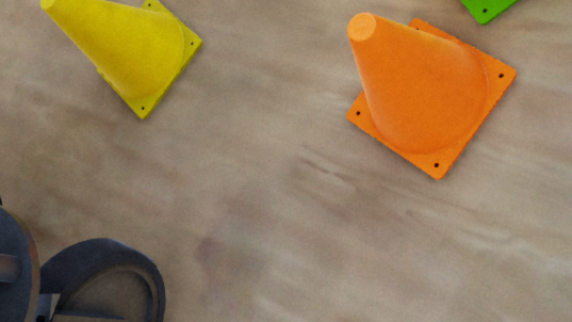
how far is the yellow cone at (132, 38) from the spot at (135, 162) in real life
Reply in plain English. Around 6.2 in.
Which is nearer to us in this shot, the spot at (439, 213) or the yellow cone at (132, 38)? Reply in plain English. Closer: the spot at (439, 213)
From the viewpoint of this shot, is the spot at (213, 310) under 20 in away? no
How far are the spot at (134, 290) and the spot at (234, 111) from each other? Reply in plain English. approx 9.4 in
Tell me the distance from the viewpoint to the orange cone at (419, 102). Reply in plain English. Its depth is about 24.1 in.
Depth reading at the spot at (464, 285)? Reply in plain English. About 25.0 in.
